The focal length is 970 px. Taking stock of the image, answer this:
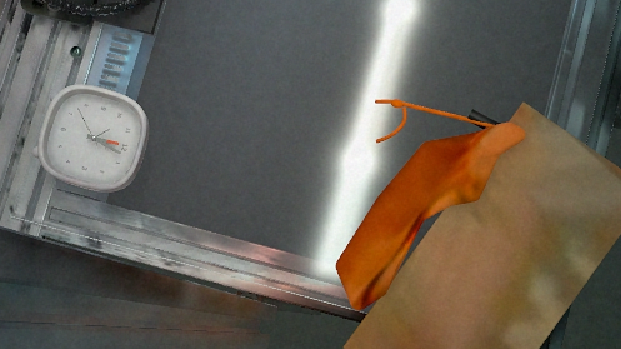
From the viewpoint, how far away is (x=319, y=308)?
0.876 metres

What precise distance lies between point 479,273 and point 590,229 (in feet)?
0.339

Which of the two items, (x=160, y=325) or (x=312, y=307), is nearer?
(x=160, y=325)

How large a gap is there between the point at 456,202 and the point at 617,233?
0.462 ft

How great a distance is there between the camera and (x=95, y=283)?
343mm

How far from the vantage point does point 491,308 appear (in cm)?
83.7

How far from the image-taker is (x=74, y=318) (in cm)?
36.5

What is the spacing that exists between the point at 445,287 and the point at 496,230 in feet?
0.218

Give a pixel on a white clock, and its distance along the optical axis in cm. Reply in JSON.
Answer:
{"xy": [79, 124], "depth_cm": 87.4}

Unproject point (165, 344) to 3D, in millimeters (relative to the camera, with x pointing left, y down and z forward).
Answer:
(70, 83, 474)

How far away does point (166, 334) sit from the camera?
0.471 meters

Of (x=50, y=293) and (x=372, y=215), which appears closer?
(x=50, y=293)

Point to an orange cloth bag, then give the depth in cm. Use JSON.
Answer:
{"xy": [466, 177], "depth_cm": 85.0}

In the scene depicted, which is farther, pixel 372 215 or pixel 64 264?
pixel 372 215

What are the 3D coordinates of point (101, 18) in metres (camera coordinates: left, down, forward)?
(0.198, -0.149, 0.926)

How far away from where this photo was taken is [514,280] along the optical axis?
0.839 m

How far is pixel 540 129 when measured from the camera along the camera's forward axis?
857mm

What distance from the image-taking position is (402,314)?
843mm

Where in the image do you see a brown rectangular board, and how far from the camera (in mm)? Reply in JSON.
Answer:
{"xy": [479, 295], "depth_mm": 840}

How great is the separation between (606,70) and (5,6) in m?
0.576
